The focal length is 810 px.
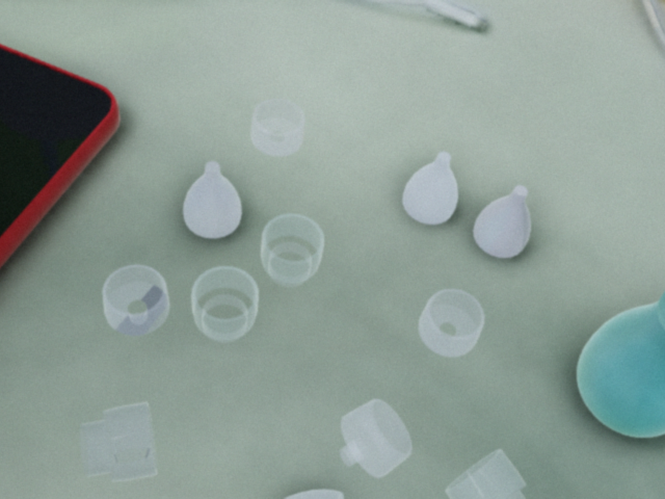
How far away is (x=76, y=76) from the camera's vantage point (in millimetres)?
300

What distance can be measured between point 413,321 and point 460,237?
4.1cm

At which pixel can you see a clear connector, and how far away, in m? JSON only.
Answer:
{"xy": [107, 448], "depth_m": 0.213}

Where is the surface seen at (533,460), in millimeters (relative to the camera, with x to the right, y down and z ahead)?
(61, 64, 245)

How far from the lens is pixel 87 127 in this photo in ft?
0.943

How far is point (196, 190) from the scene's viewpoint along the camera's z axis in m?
0.268

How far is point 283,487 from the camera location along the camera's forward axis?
0.231 meters

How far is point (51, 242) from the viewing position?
26.9cm

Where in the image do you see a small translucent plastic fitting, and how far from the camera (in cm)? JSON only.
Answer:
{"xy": [467, 312], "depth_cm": 27.2}

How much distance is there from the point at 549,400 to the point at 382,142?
0.383 ft

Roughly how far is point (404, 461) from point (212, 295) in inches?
3.19

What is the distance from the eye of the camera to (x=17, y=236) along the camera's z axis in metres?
0.261

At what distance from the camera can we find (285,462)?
0.236 metres

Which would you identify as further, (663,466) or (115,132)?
(115,132)

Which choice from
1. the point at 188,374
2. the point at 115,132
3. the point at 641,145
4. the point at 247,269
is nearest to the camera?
the point at 188,374

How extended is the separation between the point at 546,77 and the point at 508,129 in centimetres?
3.9

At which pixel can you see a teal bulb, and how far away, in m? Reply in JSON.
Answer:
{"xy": [626, 390], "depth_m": 0.233}

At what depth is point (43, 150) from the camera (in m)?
0.279

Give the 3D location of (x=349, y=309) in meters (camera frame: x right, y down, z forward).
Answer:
(0.006, 0.020, 0.268)

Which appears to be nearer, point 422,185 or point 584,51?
point 422,185
